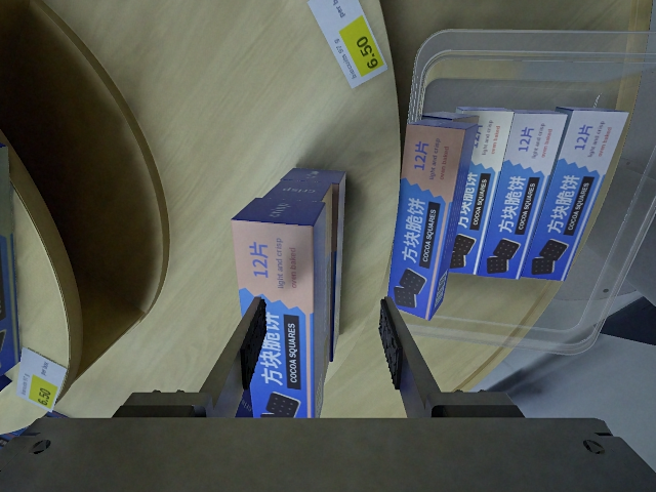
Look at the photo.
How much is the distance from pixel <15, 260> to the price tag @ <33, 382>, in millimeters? The distance of pixel <15, 260> from the price tag @ <33, 382> is about 142 mm.
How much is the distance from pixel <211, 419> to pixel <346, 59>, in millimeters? The distance of pixel <211, 419> from pixel <346, 59> is about 298 mm.
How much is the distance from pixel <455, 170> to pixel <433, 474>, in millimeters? The distance of pixel <455, 170> from pixel <433, 474> is about 281 mm.
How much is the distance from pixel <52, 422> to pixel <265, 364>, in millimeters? The distance of pixel <52, 422> from pixel <265, 364> is about 183 mm.
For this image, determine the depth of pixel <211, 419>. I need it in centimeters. The camera is separated from pixel <211, 419> by 10.0 cm.
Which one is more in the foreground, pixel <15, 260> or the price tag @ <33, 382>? From the camera's viewpoint, the closer of pixel <15, 260> and the price tag @ <33, 382> is pixel <15, 260>.
